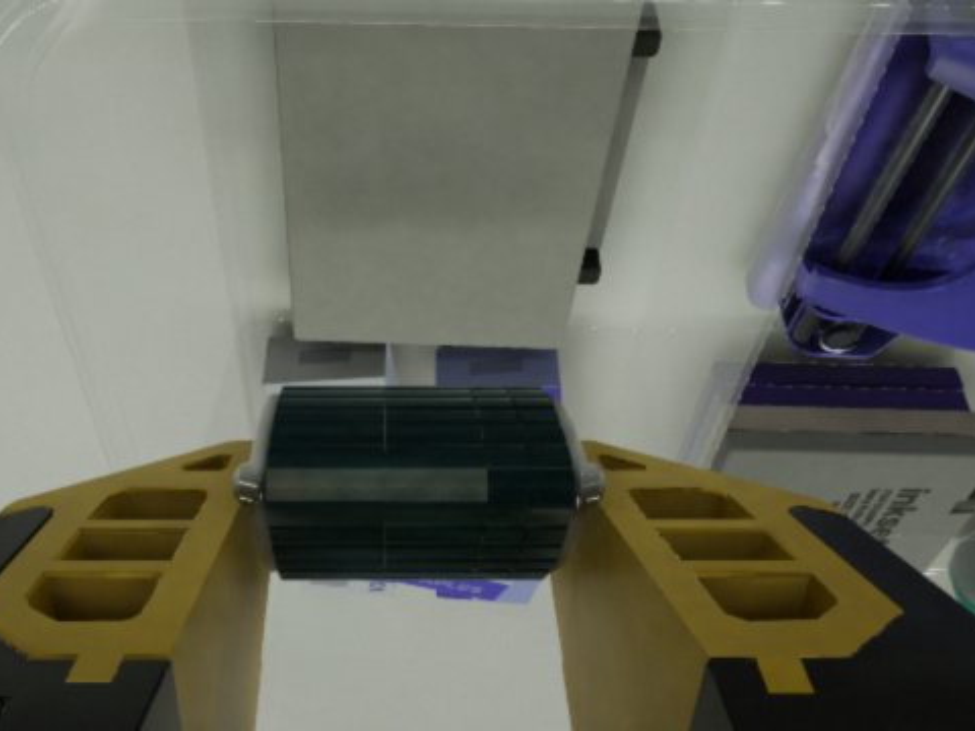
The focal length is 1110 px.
> Does the teal stamp at <407, 463> measure less than 4.6 cm from side to side? Reply YES or NO.
YES.
> The teal stamp at <407, 463> length?
Maybe 4.0 cm.
